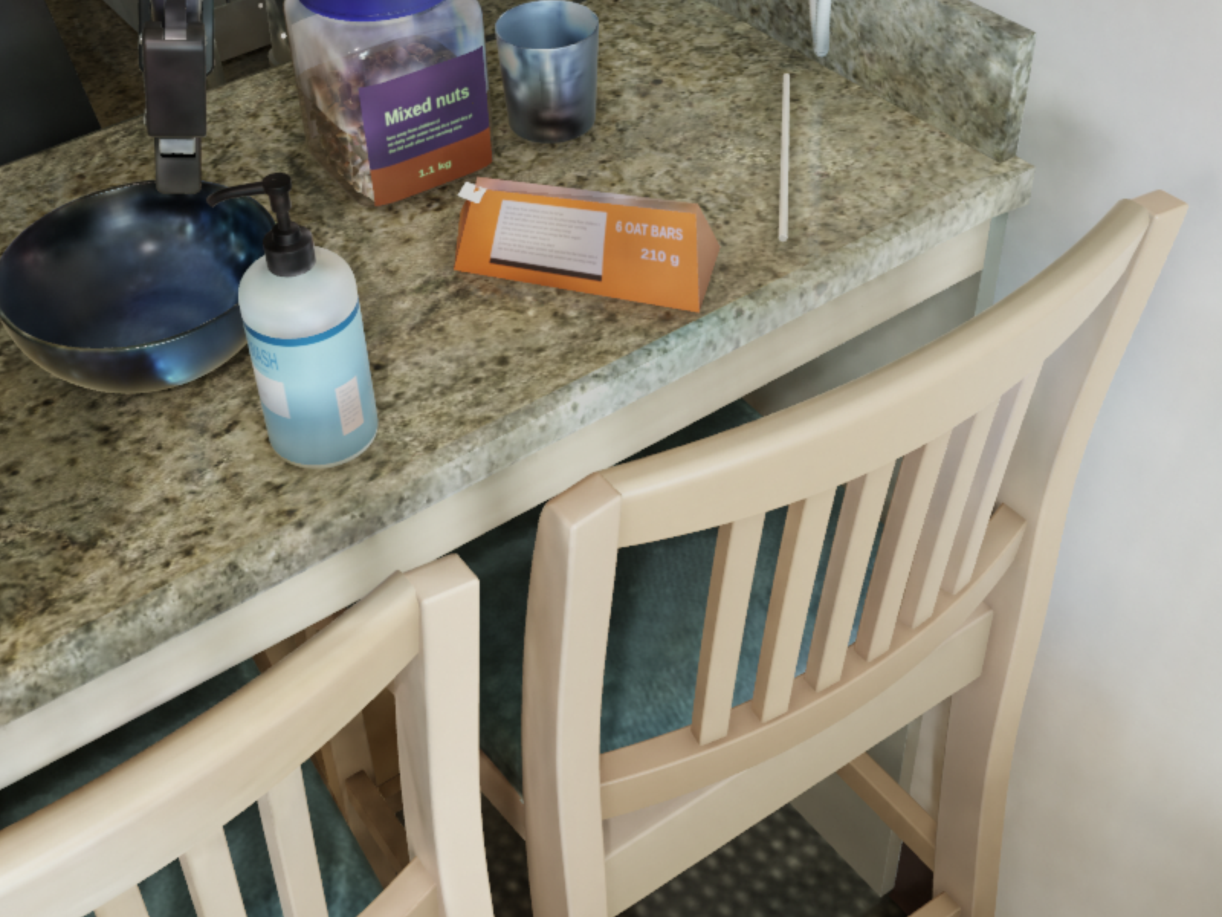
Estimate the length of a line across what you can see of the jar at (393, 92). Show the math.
Real span ≈ 14.2 cm
Opposite edges: (299, 100), (488, 84)
Apparent span = √((488 − 299)² + (100 − 84)²) = 190 px
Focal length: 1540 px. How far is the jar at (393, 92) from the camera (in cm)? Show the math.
Depth = focal length × real span ÷ apparent span = 1540 × 14.2 ÷ 190 = 115.1 cm
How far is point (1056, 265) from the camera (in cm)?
90.2
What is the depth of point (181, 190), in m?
0.759
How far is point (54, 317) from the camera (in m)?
1.017
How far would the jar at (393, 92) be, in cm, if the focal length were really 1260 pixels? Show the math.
Depth = focal length × real span ÷ apparent span = 1260 × 14.2 ÷ 190 = 94.2 cm
